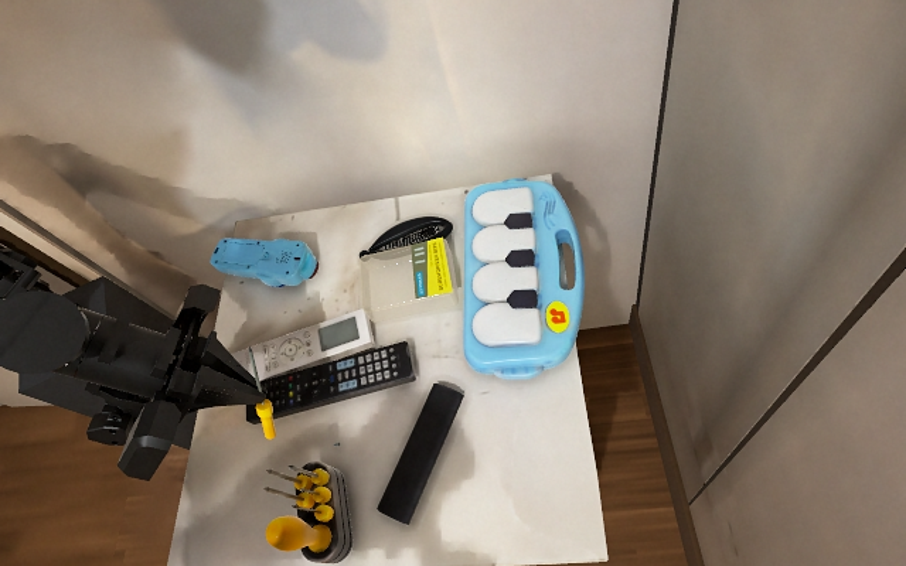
- the clear plastic case width: 12.5cm.
- closest to lens, the black elongated bar at (x=405, y=497) or the blue toy phone: The black elongated bar.
- the blue toy piano width, estimated: 14.5cm.
- the blue toy phone max extent: 15.6cm.
- estimated width of the black elongated bar at (x=405, y=497): 3.8cm.
- max dimension of the black elongated bar at (x=405, y=497): 15.1cm.
